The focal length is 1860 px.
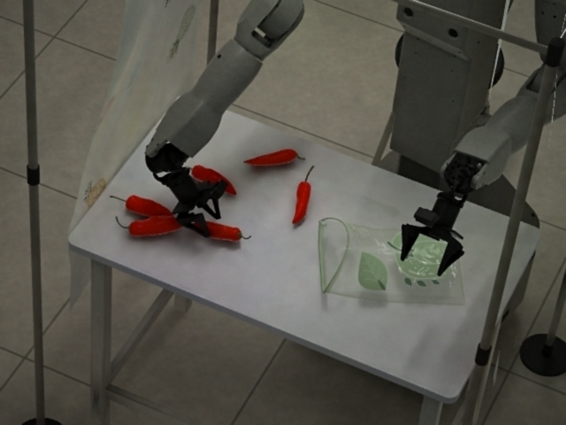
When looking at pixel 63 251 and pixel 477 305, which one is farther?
pixel 63 251

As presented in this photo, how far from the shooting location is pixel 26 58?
12.881ft

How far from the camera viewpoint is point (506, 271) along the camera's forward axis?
371.7cm

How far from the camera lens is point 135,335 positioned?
494.0cm

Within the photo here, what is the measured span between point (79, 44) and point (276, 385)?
4.952 feet

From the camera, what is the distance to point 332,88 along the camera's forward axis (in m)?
5.955

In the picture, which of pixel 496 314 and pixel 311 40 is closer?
pixel 496 314

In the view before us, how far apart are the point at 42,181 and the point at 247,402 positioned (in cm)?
101.3

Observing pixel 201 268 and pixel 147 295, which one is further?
pixel 147 295

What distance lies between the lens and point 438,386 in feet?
13.691

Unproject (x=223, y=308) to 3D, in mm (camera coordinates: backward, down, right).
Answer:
(-4297, 222, -138)

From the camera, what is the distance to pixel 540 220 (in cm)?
561.1

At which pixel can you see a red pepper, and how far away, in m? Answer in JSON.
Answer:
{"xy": [221, 230], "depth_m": 4.398}

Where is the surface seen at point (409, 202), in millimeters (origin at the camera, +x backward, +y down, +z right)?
(-4571, -25, 312)

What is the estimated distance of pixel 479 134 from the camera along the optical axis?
4.155m

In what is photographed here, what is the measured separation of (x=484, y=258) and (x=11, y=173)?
1731 mm

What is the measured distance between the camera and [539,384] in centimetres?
516.6

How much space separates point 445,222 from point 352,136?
5.807ft
